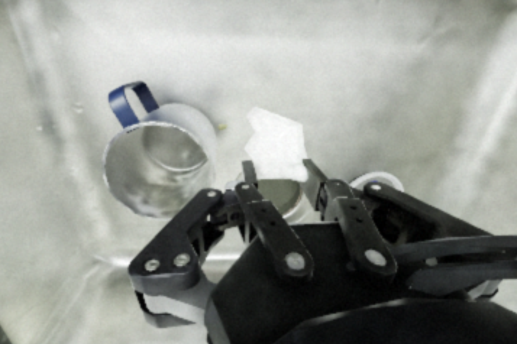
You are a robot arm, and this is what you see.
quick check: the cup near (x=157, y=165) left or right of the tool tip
Left
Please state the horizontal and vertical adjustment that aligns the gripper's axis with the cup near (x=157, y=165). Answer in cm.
12.2 centimeters to the left / 3.9 centimeters down
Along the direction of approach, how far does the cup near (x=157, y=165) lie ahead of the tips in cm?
Around 10.4 centimeters
